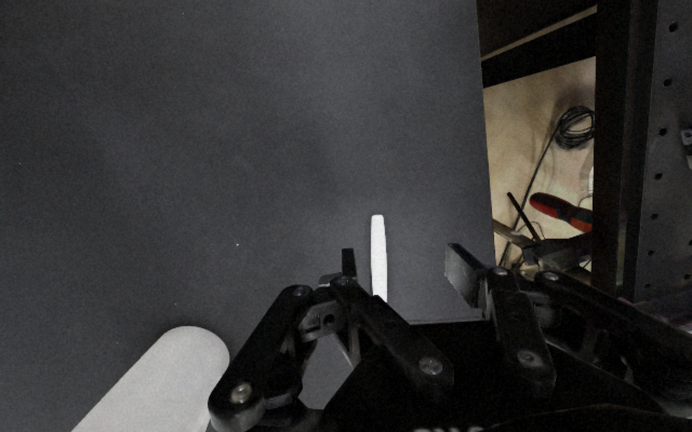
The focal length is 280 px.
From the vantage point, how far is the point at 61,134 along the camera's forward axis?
0.200 m

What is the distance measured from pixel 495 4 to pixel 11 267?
23.66 inches

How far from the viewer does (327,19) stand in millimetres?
183

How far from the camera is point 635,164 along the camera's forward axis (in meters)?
0.191

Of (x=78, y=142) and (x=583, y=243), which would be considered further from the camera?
(x=583, y=243)

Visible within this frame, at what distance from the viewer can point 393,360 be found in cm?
7.7

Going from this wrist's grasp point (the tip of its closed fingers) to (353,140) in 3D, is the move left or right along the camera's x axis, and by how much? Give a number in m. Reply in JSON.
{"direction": "left", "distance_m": 0.027}

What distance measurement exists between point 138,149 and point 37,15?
95mm

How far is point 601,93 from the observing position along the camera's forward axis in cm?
19.5

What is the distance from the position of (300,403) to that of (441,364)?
40 millimetres

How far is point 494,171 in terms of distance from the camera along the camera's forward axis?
3.224 ft

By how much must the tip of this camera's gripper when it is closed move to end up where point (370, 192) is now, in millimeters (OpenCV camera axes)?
(-13, -45, 49)

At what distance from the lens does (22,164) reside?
20.6cm

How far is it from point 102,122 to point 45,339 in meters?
0.218

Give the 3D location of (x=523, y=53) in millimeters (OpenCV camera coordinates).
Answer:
(451, -413, 699)

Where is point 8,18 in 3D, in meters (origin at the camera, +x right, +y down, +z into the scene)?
(-0.218, -0.127, 0.177)

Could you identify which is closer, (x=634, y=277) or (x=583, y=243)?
(x=634, y=277)

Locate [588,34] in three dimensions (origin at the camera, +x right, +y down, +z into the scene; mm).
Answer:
(608, -456, 690)

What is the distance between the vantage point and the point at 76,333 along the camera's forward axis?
256mm

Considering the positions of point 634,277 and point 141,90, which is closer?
point 141,90

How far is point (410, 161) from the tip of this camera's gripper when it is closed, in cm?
8.3

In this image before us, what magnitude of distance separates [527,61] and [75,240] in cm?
93.4

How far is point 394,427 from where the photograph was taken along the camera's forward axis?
0.204ft

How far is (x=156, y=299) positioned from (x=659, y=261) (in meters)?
0.411

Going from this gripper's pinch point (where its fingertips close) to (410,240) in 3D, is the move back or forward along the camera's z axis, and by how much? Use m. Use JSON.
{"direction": "forward", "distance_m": 0.064}

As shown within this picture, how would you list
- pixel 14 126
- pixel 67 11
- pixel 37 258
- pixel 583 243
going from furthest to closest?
1. pixel 583 243
2. pixel 37 258
3. pixel 14 126
4. pixel 67 11

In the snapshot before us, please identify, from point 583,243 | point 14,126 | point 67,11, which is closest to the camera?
point 67,11
